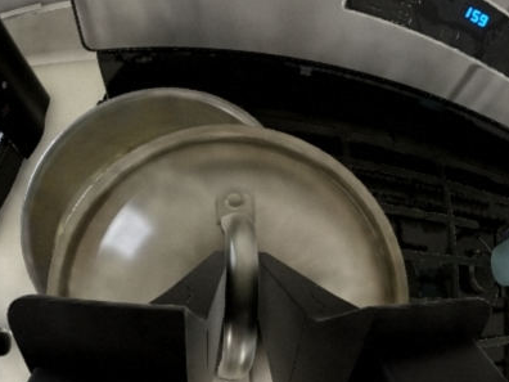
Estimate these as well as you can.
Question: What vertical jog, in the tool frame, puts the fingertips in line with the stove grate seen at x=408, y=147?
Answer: Up: 3.0 centimetres

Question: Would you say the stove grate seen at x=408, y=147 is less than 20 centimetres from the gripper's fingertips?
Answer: Nope

